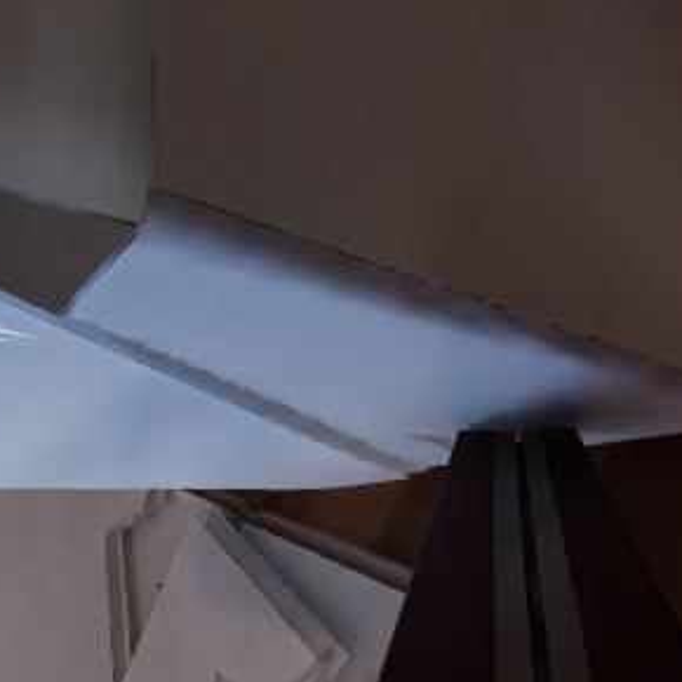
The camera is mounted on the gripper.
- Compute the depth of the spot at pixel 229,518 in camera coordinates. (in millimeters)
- 162 mm
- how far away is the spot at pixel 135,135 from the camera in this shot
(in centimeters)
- 2.5 cm
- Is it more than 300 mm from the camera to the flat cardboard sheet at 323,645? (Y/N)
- N
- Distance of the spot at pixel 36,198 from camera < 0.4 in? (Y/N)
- N
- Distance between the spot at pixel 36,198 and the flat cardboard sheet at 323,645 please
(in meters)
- 0.126 m
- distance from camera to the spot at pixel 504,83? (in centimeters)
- 3.2 cm
